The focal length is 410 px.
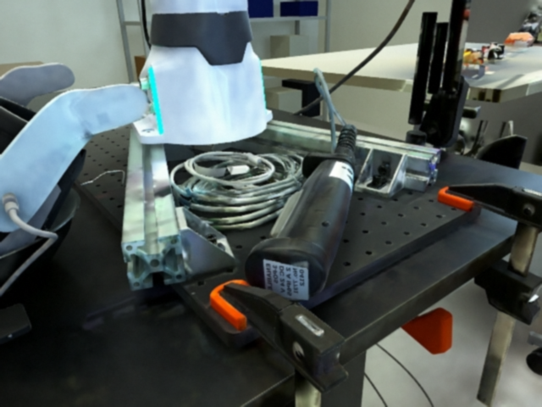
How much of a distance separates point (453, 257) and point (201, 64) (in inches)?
12.55

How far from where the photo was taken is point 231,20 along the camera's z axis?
1.469 ft

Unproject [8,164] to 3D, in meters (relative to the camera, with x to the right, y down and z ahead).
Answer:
(-0.157, -0.023, 0.247)

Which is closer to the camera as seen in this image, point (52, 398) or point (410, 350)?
point (52, 398)

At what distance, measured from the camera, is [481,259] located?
13.99 inches

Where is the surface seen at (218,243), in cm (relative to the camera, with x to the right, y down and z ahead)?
(-4.3, 3.3, 34.1)

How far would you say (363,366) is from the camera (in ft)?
1.504

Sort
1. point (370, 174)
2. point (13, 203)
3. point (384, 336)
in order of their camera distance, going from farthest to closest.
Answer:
point (370, 174) → point (384, 336) → point (13, 203)

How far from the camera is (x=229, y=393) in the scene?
23.0cm

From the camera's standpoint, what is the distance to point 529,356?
3.972 feet

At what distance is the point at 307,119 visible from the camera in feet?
2.646

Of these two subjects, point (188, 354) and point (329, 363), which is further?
point (188, 354)

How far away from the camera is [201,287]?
30.1 cm

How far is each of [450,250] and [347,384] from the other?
0.193 metres

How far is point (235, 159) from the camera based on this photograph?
473 millimetres

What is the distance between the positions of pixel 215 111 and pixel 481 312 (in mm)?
1364

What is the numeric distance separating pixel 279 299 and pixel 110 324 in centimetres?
12.9

